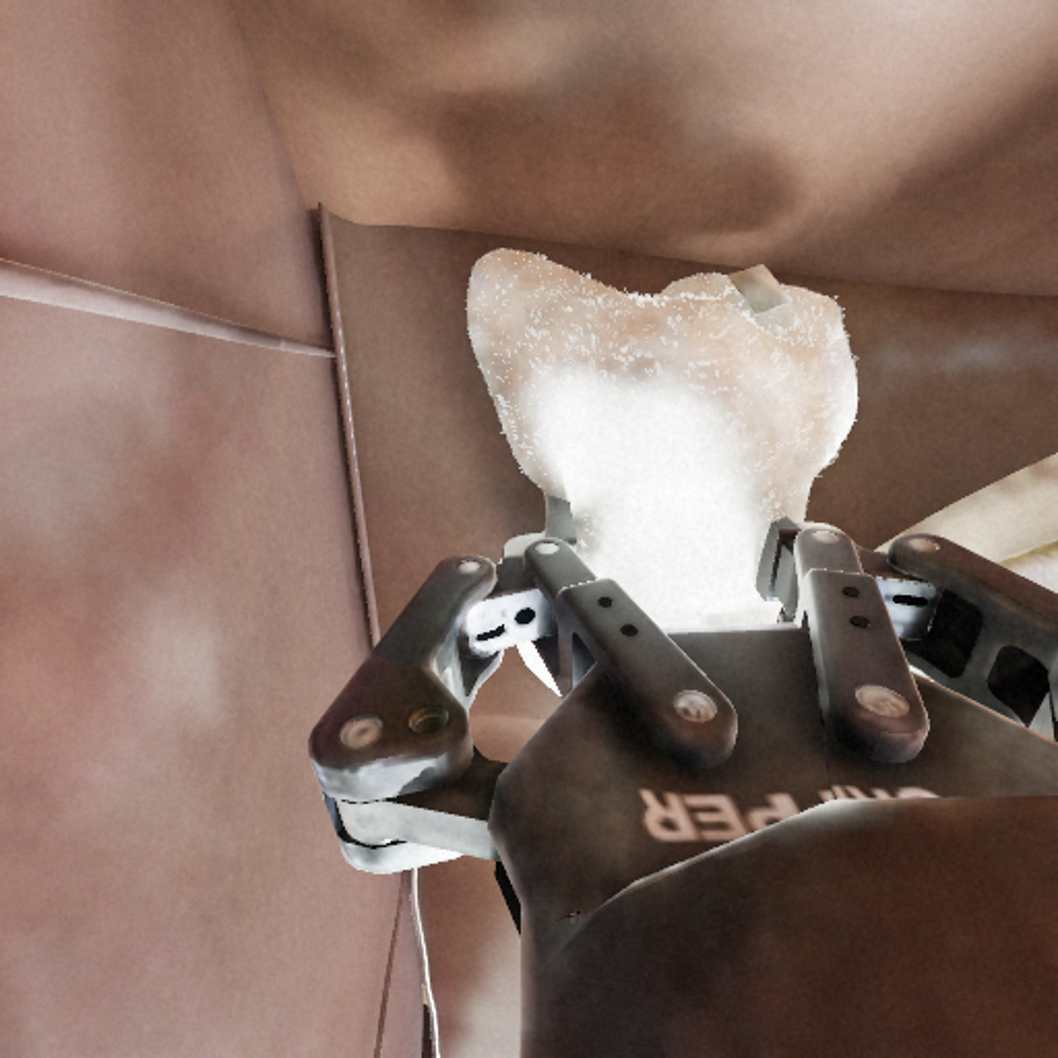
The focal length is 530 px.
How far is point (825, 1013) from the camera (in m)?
0.032
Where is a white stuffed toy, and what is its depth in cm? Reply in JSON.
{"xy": [749, 395], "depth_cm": 11.5}
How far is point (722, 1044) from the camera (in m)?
0.033
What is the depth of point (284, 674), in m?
0.140
